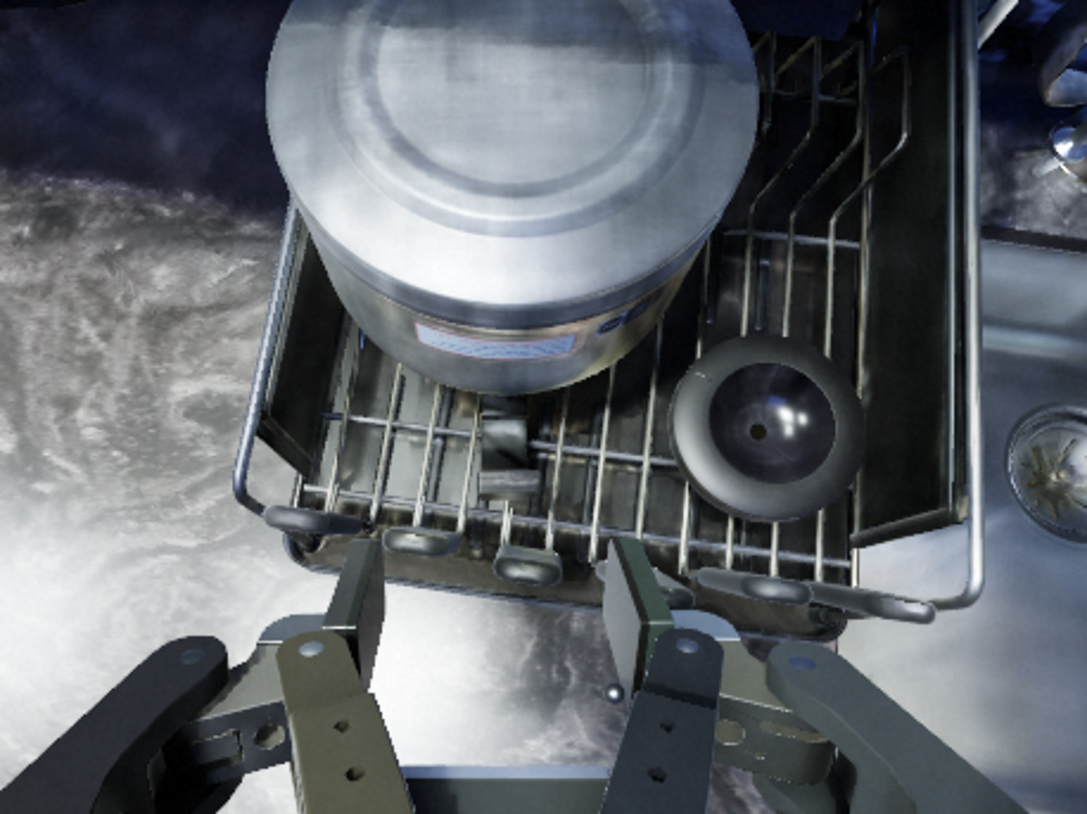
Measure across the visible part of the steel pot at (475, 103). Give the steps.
True size ≈ 16.3 cm
Edge pixels: (284, 17), (678, 289)
Apparent size = sqrt((678 - 284)^2 + (289 - 17)^2) = 479 px
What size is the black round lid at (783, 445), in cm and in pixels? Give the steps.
True size ≈ 9.0 cm
Edge pixels: (697, 359), (836, 498)
Apparent size = sqrt((836 - 697)^2 + (498 - 359)^2) = 197 px
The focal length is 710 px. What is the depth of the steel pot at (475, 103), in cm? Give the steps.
Depth = focal length * true size / apparent size = 710 * 16.3 / 479 = 24.2 cm
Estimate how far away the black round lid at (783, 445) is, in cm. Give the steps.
Depth = focal length * true size / apparent size = 710 * 9.0 / 197 = 32.4 cm
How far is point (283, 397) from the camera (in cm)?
31.1
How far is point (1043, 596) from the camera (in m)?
0.567
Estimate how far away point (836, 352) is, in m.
0.427
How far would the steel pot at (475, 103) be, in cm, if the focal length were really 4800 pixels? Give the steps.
Depth = focal length * true size / apparent size = 4800 * 16.3 / 479 = 163.3 cm
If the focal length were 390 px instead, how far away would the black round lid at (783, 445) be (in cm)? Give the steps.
Depth = focal length * true size / apparent size = 390 * 9.0 / 197 = 17.8 cm
